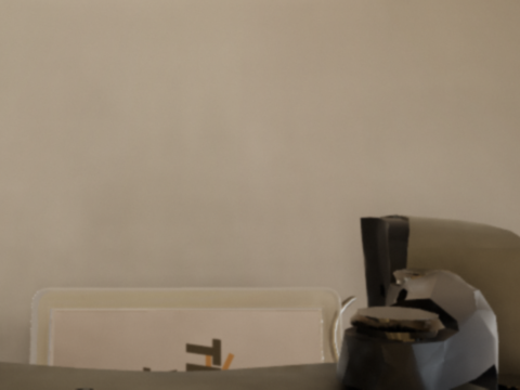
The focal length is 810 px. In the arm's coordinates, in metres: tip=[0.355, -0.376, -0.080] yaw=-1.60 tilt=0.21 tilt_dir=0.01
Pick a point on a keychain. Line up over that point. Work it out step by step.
Keychain: pixel (107, 298)
Going straight down, the gripper lands at: (175, 369)
Offset right in the image ≈ -0.013 m
Offset up in the image ≈ 0.014 m
Image right, in the arm's axes = (cos(yaw), sin(yaw)) = (cos(-1.60), sin(-1.60)) = (-0.029, -1.000)
Image up, in the arm's axes = (-sin(yaw), cos(yaw)) = (1.000, -0.029)
Move = offset right × image right + offset up × image up = -0.013 × (-0.029, -1.000) + 0.014 × (1.000, -0.029) = (0.014, 0.013) m
Goal = tip + move = (0.355, -0.376) + (0.014, 0.013) = (0.369, -0.363) m
Distance to move = √(0.014² + 0.013²) = 0.019 m
Already lined up (within 0.02 m)? 0.019 < 0.02, so yes
